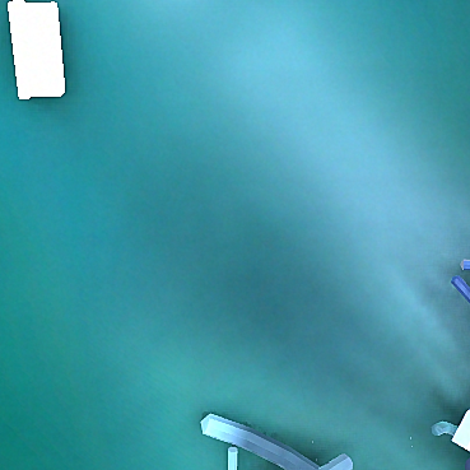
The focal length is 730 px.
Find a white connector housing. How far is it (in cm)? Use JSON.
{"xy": [46, 77], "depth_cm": 16.0}
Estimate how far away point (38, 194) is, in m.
0.177
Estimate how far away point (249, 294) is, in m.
0.186
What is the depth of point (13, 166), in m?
0.174
